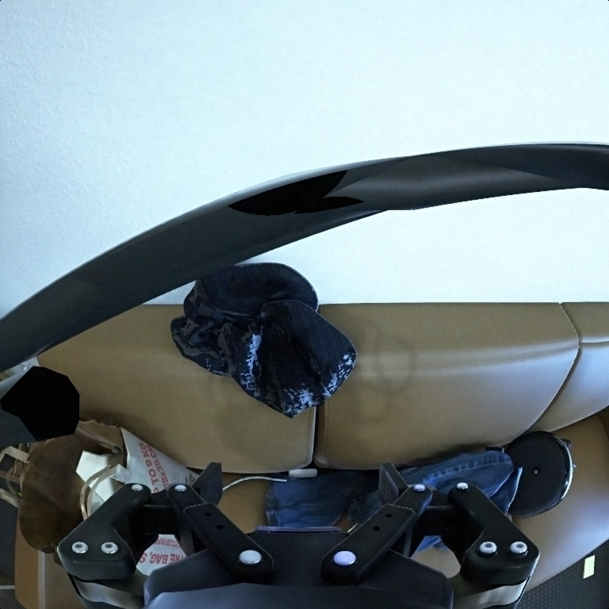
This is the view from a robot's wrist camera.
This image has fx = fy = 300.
1. Nearest to the fingers out of the dark clothing seen at column 294, row 362 and pixel column 457, row 130?
The dark clothing seen at column 294, row 362 is the closer one.
2. Nearest to the fingers out of pixel column 281, row 146 and pixel column 266, row 298?
Pixel column 266, row 298 is the closer one.
